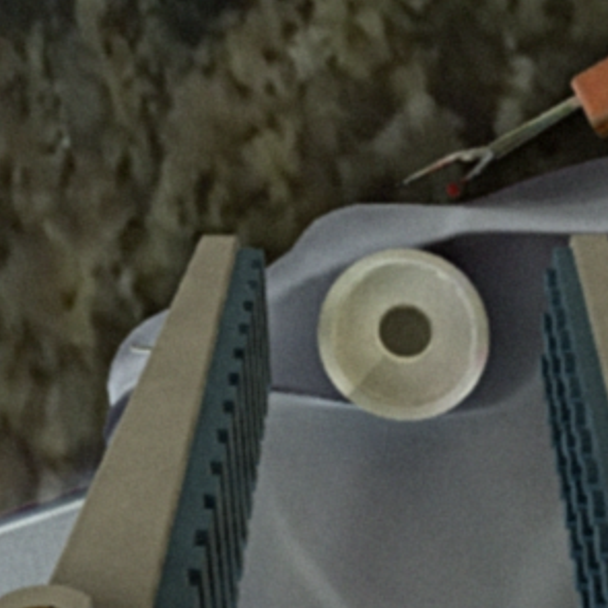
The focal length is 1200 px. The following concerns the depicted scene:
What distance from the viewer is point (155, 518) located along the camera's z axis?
0.333 feet

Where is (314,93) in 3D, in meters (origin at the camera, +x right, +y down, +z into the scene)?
(0.002, -0.042, 0.237)

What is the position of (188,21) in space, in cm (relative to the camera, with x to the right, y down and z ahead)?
(-2.4, -5.9, 25.0)

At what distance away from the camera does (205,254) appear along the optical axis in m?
0.136

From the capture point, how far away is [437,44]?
0.742 ft

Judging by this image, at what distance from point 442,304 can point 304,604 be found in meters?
0.043

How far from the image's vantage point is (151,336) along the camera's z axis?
7.78 inches

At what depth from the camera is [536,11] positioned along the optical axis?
218mm

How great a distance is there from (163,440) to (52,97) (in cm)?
17.0

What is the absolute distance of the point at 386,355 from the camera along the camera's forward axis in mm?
148

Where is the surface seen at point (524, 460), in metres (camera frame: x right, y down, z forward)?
(0.031, 0.022, 0.171)

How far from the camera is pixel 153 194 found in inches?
9.91

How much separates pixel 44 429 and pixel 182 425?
0.514ft

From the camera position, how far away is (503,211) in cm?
19.2

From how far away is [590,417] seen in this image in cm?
11.1

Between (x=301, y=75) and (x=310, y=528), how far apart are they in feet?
0.351
